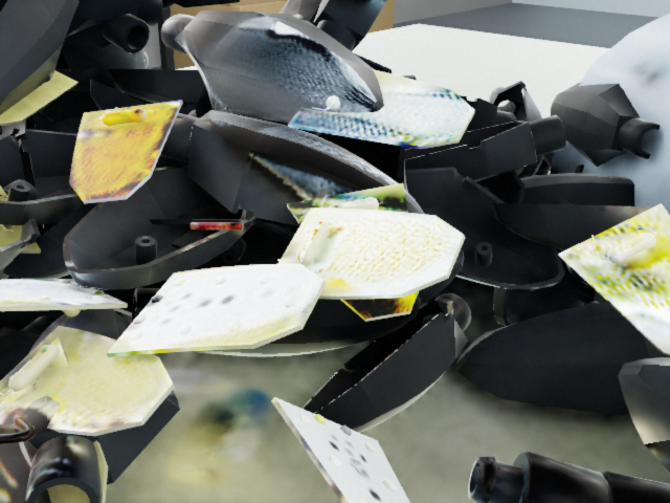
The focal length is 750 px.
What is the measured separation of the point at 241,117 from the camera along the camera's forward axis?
24.7 cm

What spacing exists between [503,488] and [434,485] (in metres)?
0.09

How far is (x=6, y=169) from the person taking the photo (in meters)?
0.26

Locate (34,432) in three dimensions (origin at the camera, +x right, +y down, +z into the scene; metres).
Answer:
(-0.065, 0.039, 0.160)

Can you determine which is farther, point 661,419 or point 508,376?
point 508,376

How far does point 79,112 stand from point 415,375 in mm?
278

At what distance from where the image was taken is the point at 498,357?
0.25 meters

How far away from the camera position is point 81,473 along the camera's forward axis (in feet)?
0.51

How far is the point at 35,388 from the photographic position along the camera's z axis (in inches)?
6.94

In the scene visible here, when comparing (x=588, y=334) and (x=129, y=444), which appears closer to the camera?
(x=129, y=444)

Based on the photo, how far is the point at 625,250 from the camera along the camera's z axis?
21.4cm

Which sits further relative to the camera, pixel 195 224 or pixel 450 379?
pixel 450 379

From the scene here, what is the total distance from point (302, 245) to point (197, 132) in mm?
72

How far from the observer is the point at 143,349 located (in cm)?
17.2

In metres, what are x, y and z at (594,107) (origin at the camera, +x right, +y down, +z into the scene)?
(0.118, -0.066, 0.340)

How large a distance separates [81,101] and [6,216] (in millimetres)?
198

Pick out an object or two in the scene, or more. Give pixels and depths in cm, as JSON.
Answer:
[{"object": "pointed dark housing", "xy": [295, 161], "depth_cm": 22.9}, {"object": "flat yellow-green panel", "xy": [35, 104], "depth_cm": 27.7}]

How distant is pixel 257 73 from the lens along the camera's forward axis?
0.791ft
